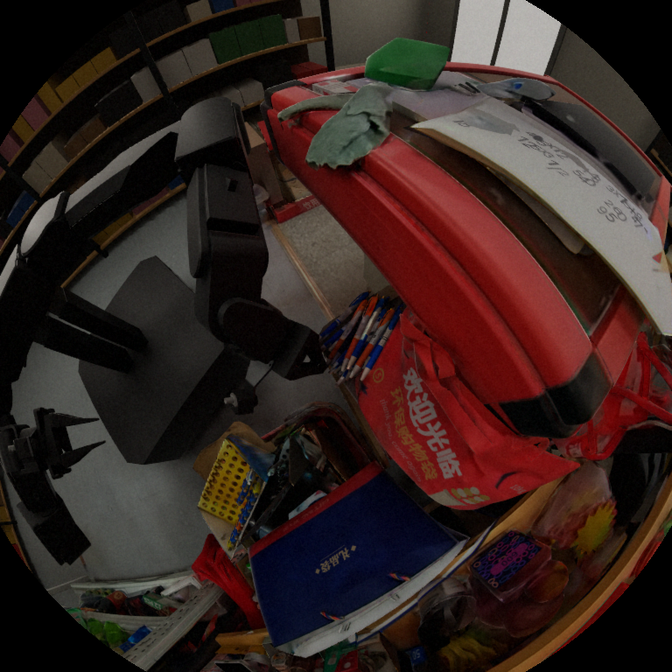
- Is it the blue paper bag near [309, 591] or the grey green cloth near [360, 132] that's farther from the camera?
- The blue paper bag.
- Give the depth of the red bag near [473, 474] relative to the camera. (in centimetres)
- 22.2cm.
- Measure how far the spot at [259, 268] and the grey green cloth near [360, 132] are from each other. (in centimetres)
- 16.6cm.
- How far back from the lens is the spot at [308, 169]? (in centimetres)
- 29.7cm.
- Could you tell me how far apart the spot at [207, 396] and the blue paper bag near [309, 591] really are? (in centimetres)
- 66.9cm.
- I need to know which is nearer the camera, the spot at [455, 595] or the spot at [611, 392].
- The spot at [455, 595].
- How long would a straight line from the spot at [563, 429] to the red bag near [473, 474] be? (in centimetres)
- 11.7cm.
